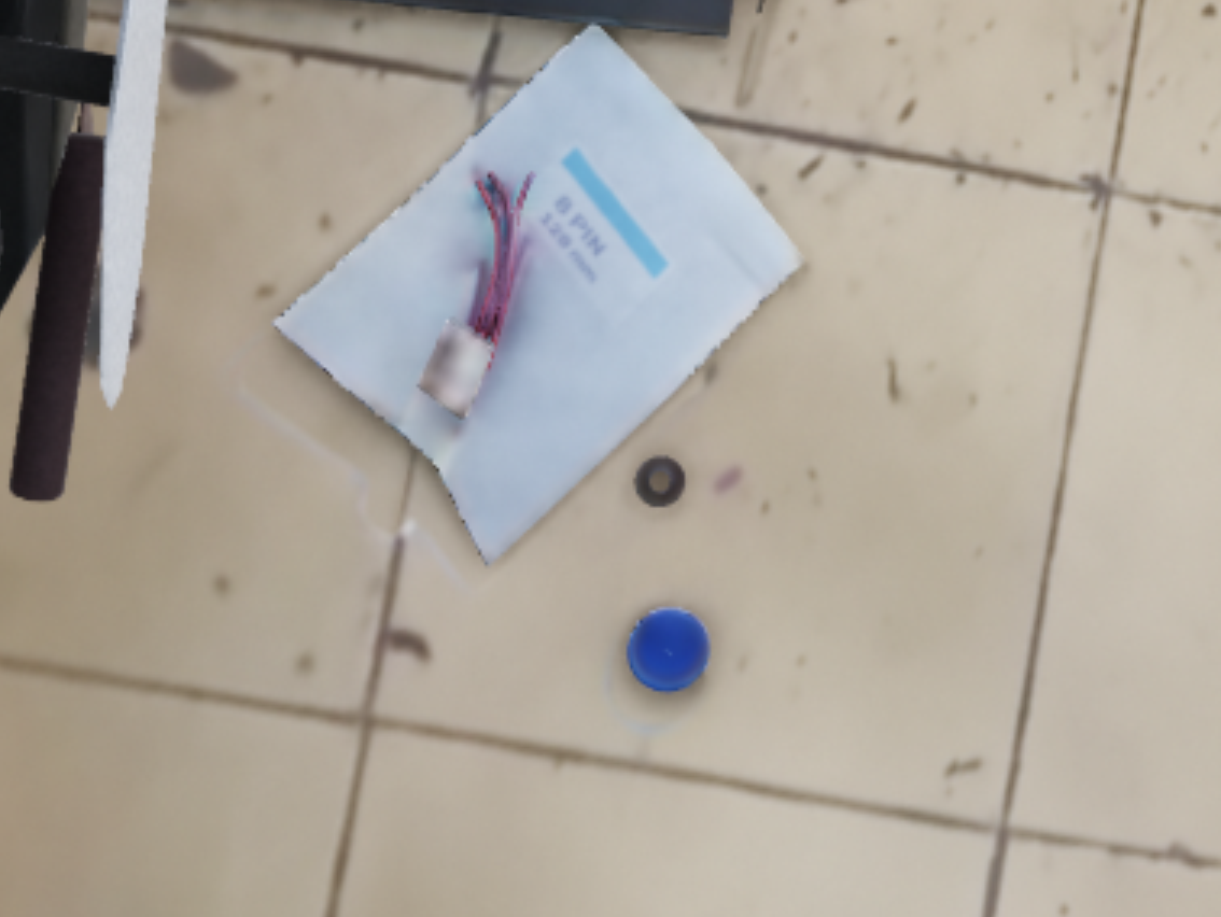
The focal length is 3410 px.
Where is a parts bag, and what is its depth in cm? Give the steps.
Location: (586, 324)
Opposite edges: (397, 429), (703, 139)
Size in the image = sqrt((703 - 397)^2 + (429 - 139)^2) = 422 px
Real size ≈ 19.2 cm
Distance from the camera = focal length * real size / size in the image = 3410 * 19.2 / 422 = 155.1 cm
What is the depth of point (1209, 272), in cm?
159.2
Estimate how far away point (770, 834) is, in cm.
155.9
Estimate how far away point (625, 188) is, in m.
1.581
